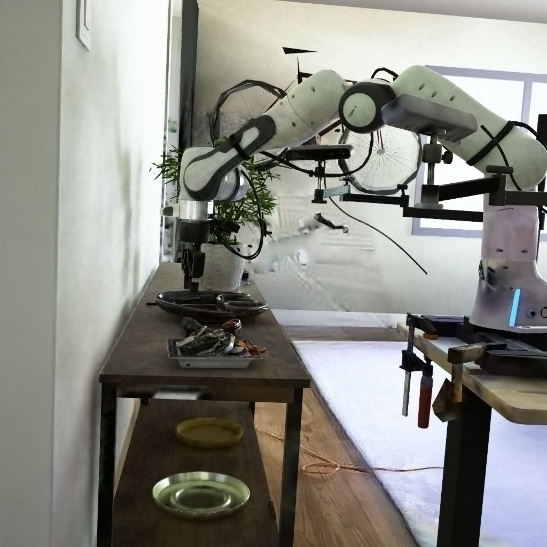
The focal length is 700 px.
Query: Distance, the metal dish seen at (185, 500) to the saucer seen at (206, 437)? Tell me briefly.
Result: About 0.37 m.
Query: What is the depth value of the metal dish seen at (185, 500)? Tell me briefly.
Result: 1.46 m.
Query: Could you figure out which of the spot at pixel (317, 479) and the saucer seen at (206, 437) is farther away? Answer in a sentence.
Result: The more distant is the spot at pixel (317, 479).
